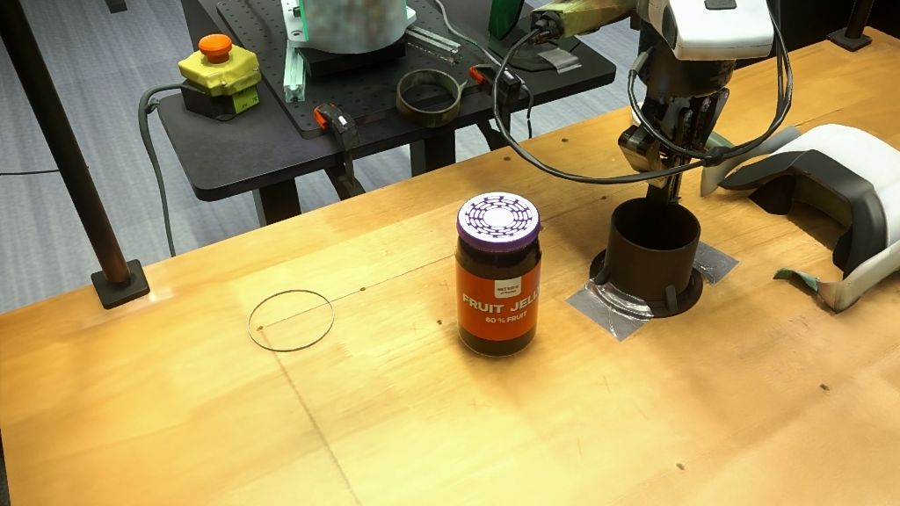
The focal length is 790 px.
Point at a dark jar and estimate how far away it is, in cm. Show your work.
Pixel: (501, 278)
Opposite edges: (456, 295), (539, 295)
Size in the image = 539 - 456 = 83 px
Actual size ≈ 6.9 cm
Depth = focal length · actual size / size in the image = 790 · 6.9 / 83 = 65.7 cm
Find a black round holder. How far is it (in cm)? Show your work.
Pixel: (636, 265)
Opposite edges: (590, 318), (696, 217)
Size in the image = √((696 - 590)² + (318 - 217)²) = 146 px
Actual size ≈ 13.4 cm
Depth = focal length · actual size / size in the image = 790 · 13.4 / 146 = 72.5 cm
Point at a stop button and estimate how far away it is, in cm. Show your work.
Pixel: (230, 74)
Opposite edges: (219, 34), (219, 121)
Size in the image = 121 - 34 = 87 px
Actual size ≈ 11.0 cm
Depth = focal length · actual size / size in the image = 790 · 11.0 / 87 = 99.9 cm
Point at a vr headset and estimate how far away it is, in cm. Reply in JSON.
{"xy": [812, 170], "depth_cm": 76.4}
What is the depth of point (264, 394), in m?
0.66
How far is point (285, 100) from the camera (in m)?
1.04
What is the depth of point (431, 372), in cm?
67.4
